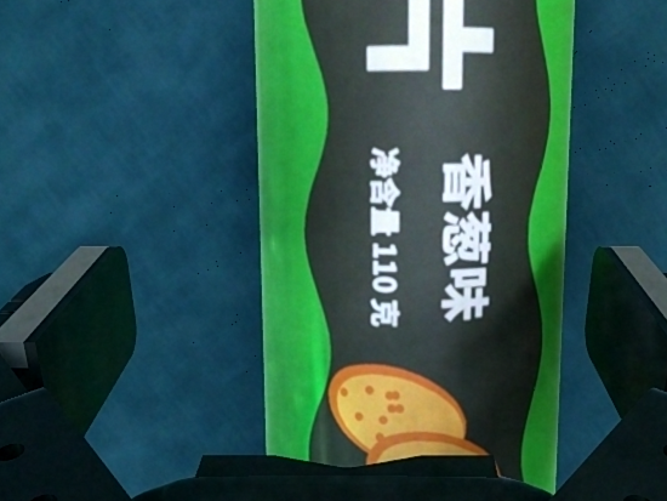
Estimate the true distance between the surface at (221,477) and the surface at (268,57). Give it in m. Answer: 0.089 meters.
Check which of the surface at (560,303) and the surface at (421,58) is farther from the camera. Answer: The surface at (560,303).
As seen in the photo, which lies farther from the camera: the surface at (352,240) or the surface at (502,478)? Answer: The surface at (352,240).
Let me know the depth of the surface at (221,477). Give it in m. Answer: 0.075 meters.
